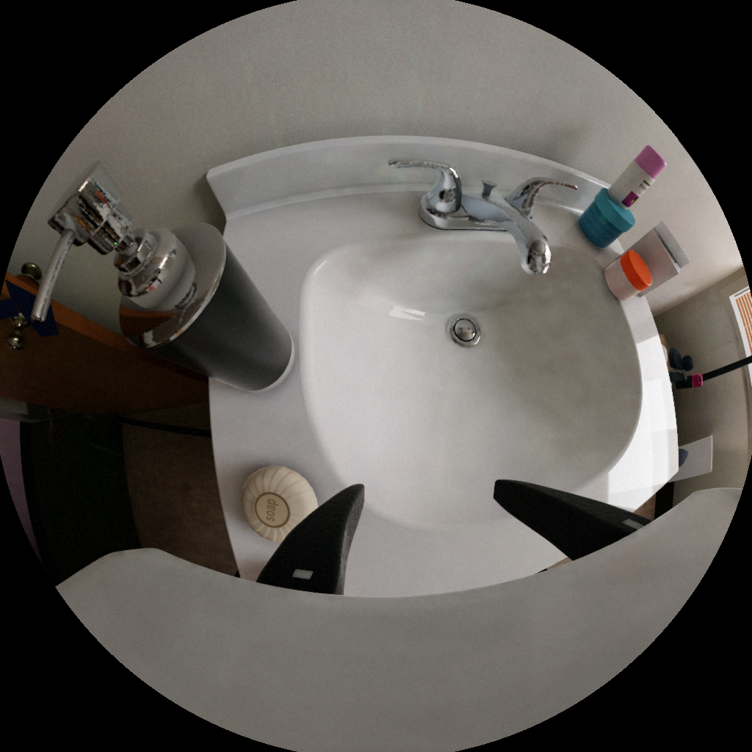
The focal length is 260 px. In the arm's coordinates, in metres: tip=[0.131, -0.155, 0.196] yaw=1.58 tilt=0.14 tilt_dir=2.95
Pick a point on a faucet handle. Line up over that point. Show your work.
Faucet handle: at (443, 192)
Spot straight below the gripper: (408, 470)
Gap right in the picture ≈ 0.029 m
Gap up in the picture ≈ 0.258 m
Picture right, in the arm's axes = (cos(yaw), sin(yaw)) = (cos(1.58), sin(1.58)) = (-0.009, 1.000)
Picture up, in the arm's axes = (-sin(yaw), cos(yaw)) = (-1.000, -0.009)
Move = gap right · picture right + gap up · picture up = 0.029 · (-0.009, 1.000) + 0.258 · (-1.000, -0.009) = (-0.258, 0.027) m
Target = tip + move = (0.131, -0.155) + (-0.258, 0.027) = (-0.127, -0.128) m
Distance to move = √((-0.258)² + 0.027²) = 0.259 m
Lined up before the move (within 0.02 m)? 0.259 ≥ 0.02, so no
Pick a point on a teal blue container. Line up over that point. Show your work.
Teal blue container: at (591, 224)
Spot straight below the gripper: (408, 470)
Gap right in the picture ≈ 0.270 m
Gap up in the picture ≈ 0.304 m
Picture right, in the arm's axes = (cos(yaw), sin(yaw)) = (cos(1.58), sin(1.58)) = (-0.009, 1.000)
Picture up, in the arm's axes = (-sin(yaw), cos(yaw)) = (-1.000, -0.009)
Move = gap right · picture right + gap up · picture up = 0.270 · (-0.009, 1.000) + 0.304 · (-1.000, -0.009) = (-0.306, 0.267) m
Target = tip + move = (0.131, -0.155) + (-0.306, 0.267) = (-0.175, 0.112) m
Distance to move = √((-0.306)² + 0.267²) = 0.406 m
Lined up before the move (within 0.02 m)? 0.406 ≥ 0.02, so no
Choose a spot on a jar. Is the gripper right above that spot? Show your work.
Jar: at (622, 288)
Spot straight below the gripper: (408, 470)
Gap right in the picture ≈ 0.290 m
Gap up in the picture ≈ 0.202 m
Picture right, in the arm's axes = (cos(yaw), sin(yaw)) = (cos(1.58), sin(1.58)) = (-0.009, 1.000)
Picture up, in the arm's axes = (-sin(yaw), cos(yaw)) = (-1.000, -0.009)
Move = gap right · picture right + gap up · picture up = 0.290 · (-0.009, 1.000) + 0.202 · (-1.000, -0.009) = (-0.205, 0.288) m
Target = tip + move = (0.131, -0.155) + (-0.205, 0.288) = (-0.074, 0.133) m
Distance to move = √((-0.205)² + 0.288²) = 0.354 m
Lined up (within 0.02 m)? 0.354 ≥ 0.02, so no
